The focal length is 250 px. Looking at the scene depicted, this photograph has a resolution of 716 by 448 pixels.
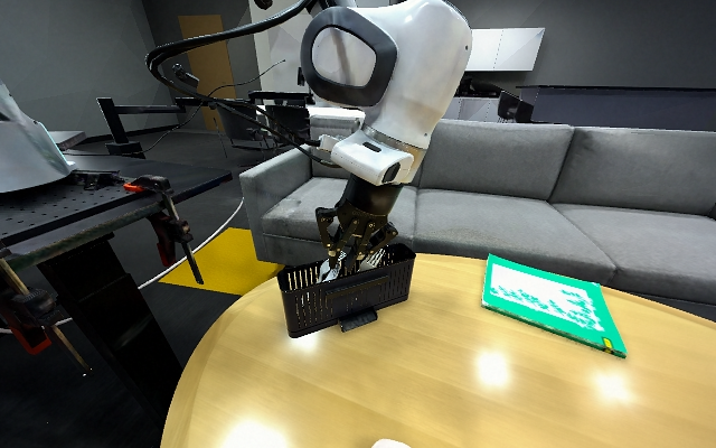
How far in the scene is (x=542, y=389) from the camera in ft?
1.24

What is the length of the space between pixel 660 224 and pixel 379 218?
151.7 centimetres

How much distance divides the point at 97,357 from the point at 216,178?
39.61 inches

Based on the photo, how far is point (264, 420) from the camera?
33.2 cm

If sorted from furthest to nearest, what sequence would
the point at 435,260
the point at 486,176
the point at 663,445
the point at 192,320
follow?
the point at 486,176 > the point at 192,320 > the point at 435,260 > the point at 663,445

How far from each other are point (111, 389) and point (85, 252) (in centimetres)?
78.8

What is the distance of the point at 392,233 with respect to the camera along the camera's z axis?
0.39m

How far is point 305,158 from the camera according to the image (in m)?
1.52

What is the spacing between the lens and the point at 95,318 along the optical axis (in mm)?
460

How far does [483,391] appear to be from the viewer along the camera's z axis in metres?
0.37

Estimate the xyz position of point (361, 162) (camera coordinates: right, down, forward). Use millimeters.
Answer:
(4, -63, 254)

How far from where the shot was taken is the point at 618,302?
1.784 ft

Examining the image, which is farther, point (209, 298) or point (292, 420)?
point (209, 298)

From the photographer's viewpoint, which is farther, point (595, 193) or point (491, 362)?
point (595, 193)

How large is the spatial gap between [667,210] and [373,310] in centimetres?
171.0

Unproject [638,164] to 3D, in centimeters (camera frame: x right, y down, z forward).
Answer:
(135.3, -28.9, 119.4)

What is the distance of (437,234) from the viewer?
0.99 metres
